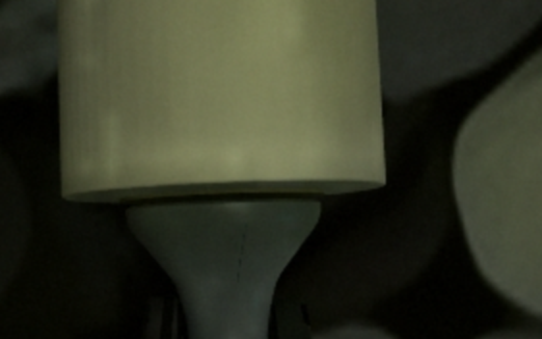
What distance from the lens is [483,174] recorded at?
0.198 m

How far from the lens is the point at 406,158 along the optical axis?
0.613ft

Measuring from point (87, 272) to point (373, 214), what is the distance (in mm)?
95

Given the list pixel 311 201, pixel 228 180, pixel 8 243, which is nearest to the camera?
pixel 228 180

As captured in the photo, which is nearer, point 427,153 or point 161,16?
point 161,16

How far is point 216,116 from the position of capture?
8.7 cm

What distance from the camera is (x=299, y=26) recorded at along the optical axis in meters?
0.093

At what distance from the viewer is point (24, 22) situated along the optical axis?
0.201 meters

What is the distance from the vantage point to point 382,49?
0.654 feet

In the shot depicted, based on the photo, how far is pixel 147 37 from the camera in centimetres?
8.9

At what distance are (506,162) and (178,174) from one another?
0.145 meters

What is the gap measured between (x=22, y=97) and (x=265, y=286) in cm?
12.0

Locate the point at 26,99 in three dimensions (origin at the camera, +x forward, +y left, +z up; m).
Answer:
(0.188, 0.080, 0.023)

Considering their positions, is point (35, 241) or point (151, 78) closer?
point (151, 78)

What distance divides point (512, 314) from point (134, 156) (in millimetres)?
144

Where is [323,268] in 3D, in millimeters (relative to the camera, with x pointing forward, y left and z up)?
(183, -15, -30)

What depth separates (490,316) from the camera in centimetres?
18.7
